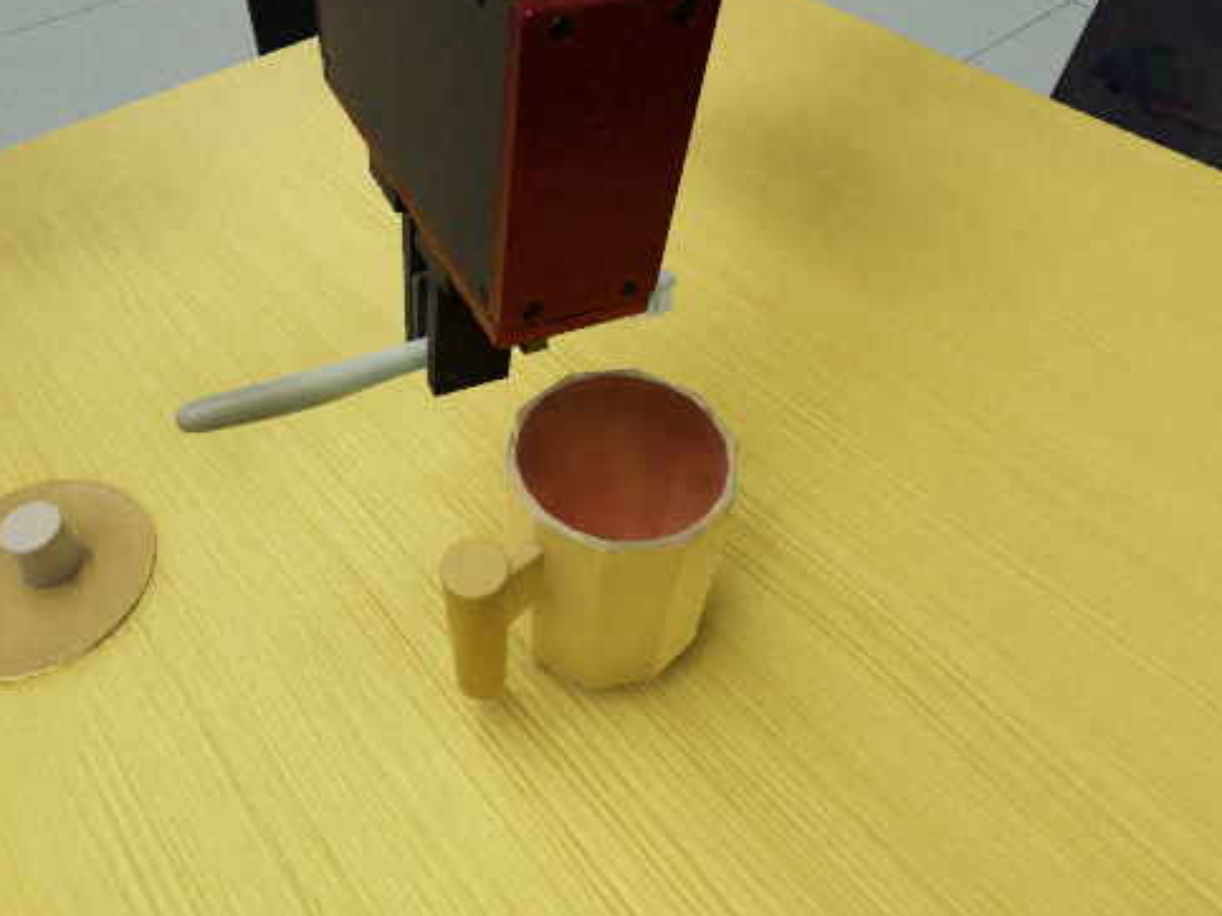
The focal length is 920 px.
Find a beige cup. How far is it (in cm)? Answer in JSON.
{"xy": [618, 519], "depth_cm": 40.1}
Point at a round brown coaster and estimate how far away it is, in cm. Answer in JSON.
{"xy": [3, 631], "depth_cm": 38.1}
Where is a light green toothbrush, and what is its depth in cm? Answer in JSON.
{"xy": [330, 383], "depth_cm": 30.6}
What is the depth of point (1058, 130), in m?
0.628
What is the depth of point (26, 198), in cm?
58.8
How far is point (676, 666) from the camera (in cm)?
37.0
